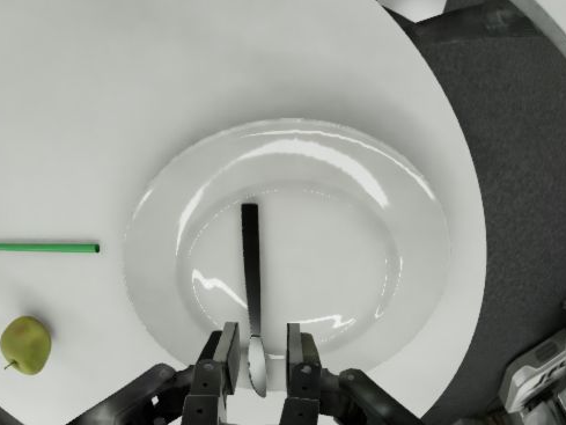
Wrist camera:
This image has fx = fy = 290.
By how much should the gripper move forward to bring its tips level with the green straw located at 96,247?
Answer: 6.8 cm
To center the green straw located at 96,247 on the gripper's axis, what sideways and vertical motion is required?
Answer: left by 15.1 cm, up by 3.3 cm
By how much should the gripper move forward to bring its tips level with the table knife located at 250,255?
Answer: 5.4 cm
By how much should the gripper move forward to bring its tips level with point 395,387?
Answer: 13.8 cm
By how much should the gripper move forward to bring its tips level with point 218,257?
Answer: 6.2 cm
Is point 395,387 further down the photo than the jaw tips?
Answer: yes
